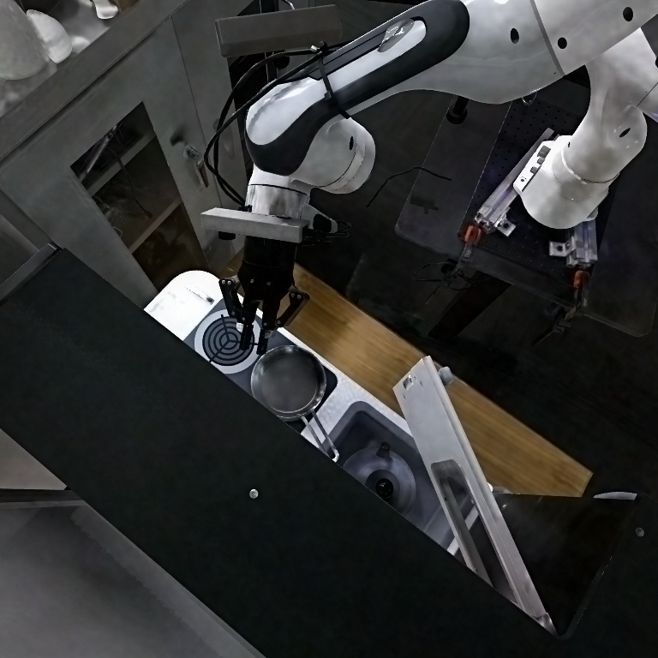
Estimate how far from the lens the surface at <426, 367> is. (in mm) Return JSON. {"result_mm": 469}
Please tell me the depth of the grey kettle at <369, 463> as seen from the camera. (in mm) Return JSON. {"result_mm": 774}
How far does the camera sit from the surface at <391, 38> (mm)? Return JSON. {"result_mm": 446}
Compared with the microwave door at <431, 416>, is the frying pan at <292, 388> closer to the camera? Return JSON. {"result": false}
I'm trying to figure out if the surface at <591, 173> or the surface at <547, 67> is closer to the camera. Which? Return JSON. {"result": "surface at <547, 67>"}
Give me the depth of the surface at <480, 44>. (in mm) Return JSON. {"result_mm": 430}
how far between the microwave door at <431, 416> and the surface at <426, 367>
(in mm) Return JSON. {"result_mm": 64}
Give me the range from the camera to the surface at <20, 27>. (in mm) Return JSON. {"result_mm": 682}
